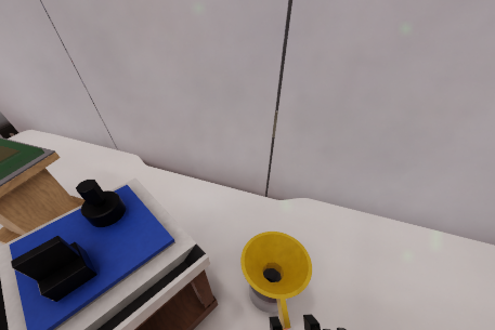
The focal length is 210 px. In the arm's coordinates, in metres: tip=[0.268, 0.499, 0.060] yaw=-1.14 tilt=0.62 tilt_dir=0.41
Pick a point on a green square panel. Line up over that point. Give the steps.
Green square panel: pixel (7, 156)
Spot straight below the gripper: (290, 327)
Offset right in the picture: about -0.328 m
Offset up in the picture: about 0.197 m
Picture right, in the arm's axes = (cos(yaw), sin(yaw)) = (cos(-1.14), sin(-1.14)) = (0.418, -0.909)
Picture up, in the arm's axes = (-sin(yaw), cos(yaw)) = (0.909, 0.418)
Move = offset right * picture right + offset up * picture up = -0.328 * (0.418, -0.909) + 0.197 * (0.909, 0.418) = (0.042, 0.380) m
Goal = tip + move = (0.268, 0.499) + (0.042, 0.380) = (0.310, 0.879) m
Distance to move = sqrt(0.042^2 + 0.380^2) = 0.382 m
Lined up before moving (within 0.02 m)? 0.382 >= 0.02, so no
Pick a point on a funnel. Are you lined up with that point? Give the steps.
Funnel: pixel (272, 243)
Spot straight below the gripper: (290, 327)
Offset right in the picture: about 0.000 m
Offset up in the picture: about 0.085 m
Picture right, in the arm's axes = (cos(yaw), sin(yaw)) = (cos(-1.14), sin(-1.14)) = (0.418, -0.909)
Picture up, in the arm's axes = (-sin(yaw), cos(yaw)) = (0.909, 0.418)
Move = offset right * picture right + offset up * picture up = 0.000 * (0.418, -0.909) + 0.085 * (0.909, 0.418) = (0.077, 0.036) m
Goal = tip + move = (0.268, 0.499) + (0.077, 0.036) = (0.345, 0.535) m
Distance to move = sqrt(0.077^2 + 0.036^2) = 0.085 m
Lined up (within 0.02 m)? 0.085 >= 0.02, so no
